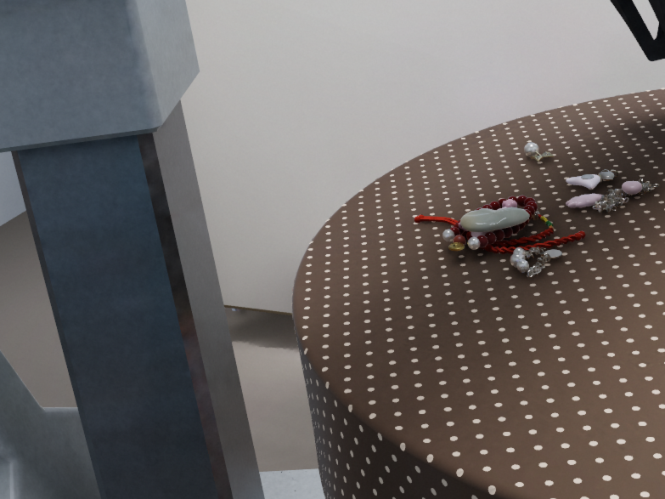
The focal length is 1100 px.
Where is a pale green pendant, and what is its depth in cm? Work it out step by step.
Position in the image: (475, 224)
Opposite edges: (460, 220), (528, 218)
Apparent size = sqrt((528 - 460)^2 + (220 - 218)^2) = 68 px
Real size ≈ 4.2 cm
Distance from the camera = focal length * real size / apparent size = 1100 * 4.2 / 68 = 67.9 cm
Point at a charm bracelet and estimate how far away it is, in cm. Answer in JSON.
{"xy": [592, 201], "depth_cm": 73.2}
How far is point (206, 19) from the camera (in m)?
1.939
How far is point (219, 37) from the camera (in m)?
1.935
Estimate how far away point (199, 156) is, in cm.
204.2
